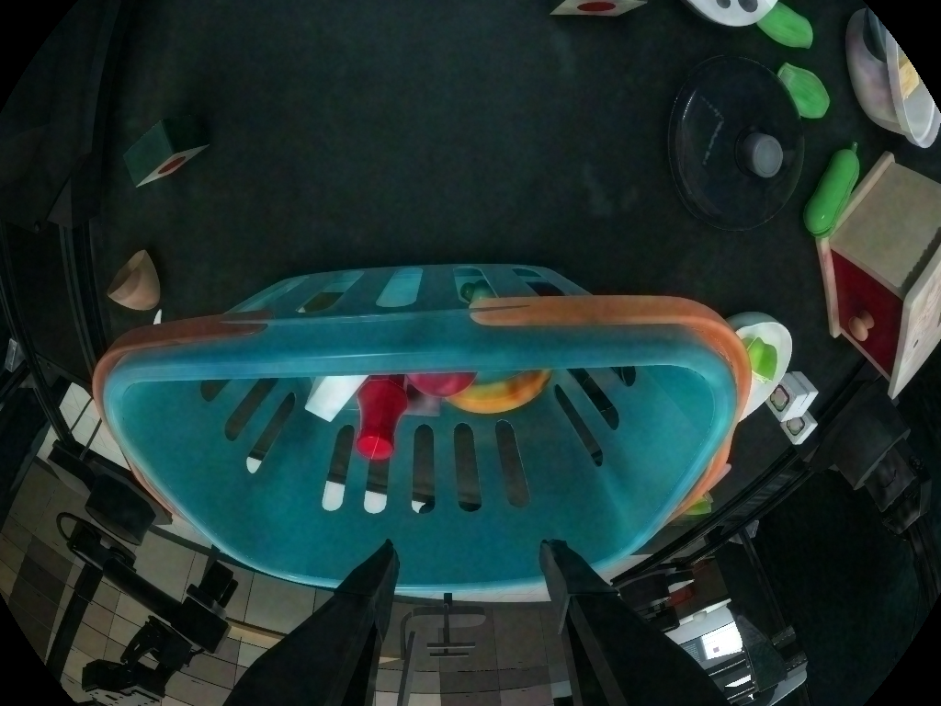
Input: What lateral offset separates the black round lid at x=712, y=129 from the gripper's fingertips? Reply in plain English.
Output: It comes to 13.3 cm to the right.
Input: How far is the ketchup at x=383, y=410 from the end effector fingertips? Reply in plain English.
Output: About 10.0 cm straight-line.
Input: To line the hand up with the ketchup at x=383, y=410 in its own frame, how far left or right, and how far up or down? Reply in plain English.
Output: To center the ketchup at x=383, y=410 on the tool axis, the gripper moves 4.6 cm to the left and 1.2 cm down.
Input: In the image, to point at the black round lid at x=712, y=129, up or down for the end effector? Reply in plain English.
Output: Shift up.
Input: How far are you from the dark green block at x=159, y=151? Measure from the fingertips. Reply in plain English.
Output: I'd put it at 22.2 cm.
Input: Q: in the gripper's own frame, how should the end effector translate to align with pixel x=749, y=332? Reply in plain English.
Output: About 23.7 cm to the right and 0.4 cm up.
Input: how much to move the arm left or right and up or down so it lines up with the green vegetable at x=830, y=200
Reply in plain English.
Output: Jog 26.0 cm to the right and 12.9 cm up.
